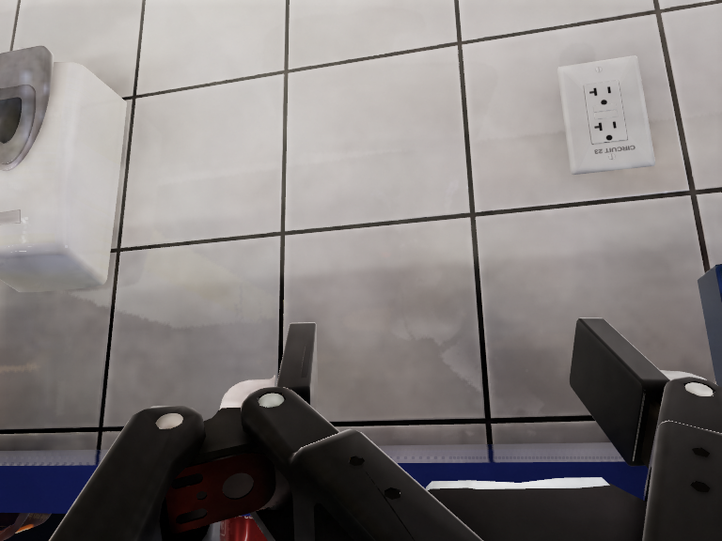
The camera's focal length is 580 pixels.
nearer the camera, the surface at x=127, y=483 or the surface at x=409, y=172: surface at x=127, y=483
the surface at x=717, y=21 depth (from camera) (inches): 23
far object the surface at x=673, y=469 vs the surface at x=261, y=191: surface at x=261, y=191
